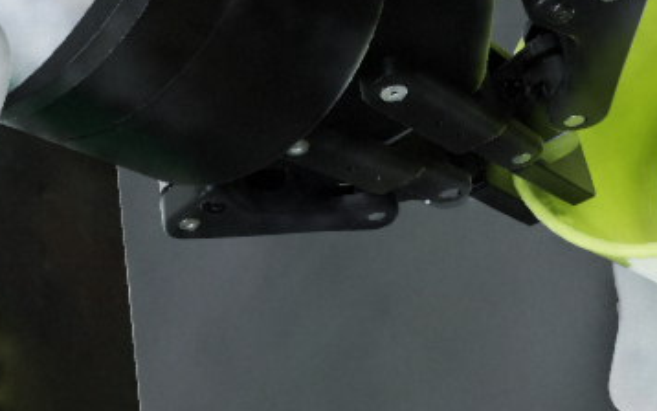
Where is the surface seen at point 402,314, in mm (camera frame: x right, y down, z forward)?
(31, 46, 461)

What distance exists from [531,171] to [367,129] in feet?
0.179

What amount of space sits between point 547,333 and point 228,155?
0.838 feet

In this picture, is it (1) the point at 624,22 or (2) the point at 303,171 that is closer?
(1) the point at 624,22

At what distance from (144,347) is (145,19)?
0.419 m

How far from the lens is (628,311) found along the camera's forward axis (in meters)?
0.376

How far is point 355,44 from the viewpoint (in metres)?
0.183

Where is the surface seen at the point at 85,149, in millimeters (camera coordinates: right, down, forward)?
(-41, -9, 187)

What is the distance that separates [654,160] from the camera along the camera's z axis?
1.171ft

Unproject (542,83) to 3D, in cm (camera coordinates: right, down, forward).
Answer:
(4.9, -2.8, 25.0)

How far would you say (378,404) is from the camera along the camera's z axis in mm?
457

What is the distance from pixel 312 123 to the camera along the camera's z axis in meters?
0.188

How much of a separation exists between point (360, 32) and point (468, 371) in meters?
0.273

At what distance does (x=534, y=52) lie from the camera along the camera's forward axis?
0.253m

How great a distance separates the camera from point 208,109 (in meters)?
0.175

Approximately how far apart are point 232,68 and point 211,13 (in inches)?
0.43

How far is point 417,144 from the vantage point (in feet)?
0.847

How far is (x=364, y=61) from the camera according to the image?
21.7cm
